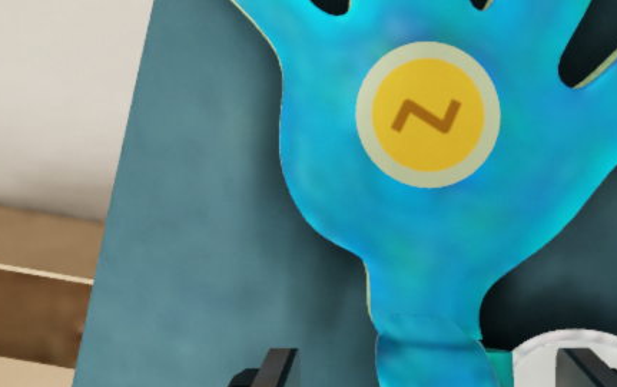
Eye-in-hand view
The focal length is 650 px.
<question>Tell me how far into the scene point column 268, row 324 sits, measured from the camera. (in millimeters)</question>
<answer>182</answer>
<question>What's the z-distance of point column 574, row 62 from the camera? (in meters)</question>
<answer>0.166</answer>
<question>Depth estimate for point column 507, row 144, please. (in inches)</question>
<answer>5.9</answer>
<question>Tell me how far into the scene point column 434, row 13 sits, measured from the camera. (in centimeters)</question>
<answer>15.0</answer>
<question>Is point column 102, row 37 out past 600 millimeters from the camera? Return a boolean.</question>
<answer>True</answer>
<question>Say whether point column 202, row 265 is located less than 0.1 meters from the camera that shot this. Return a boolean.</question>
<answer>False</answer>
